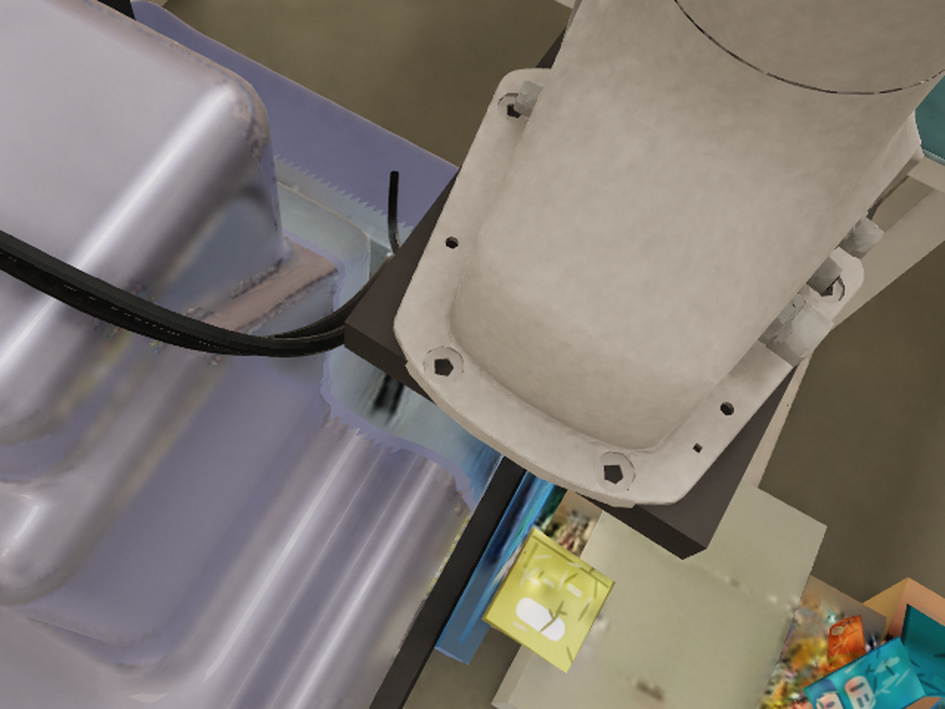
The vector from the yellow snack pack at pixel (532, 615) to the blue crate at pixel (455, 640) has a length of 77 mm.
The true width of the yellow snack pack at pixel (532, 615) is 94 mm.
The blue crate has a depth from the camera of 866 mm.
